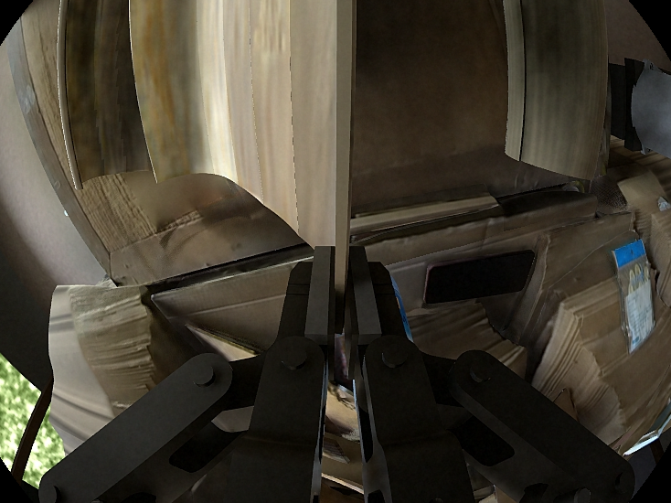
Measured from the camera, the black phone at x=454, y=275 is 32.8 centimeters away.
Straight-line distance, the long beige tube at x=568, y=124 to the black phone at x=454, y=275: 23.0 centimeters.
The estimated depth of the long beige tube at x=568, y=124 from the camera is 15.1 centimeters.
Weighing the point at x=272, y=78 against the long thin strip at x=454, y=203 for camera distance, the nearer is the point at x=272, y=78.
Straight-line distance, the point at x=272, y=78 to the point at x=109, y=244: 47.8 centimeters.
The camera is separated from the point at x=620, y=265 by 26.1 centimeters.
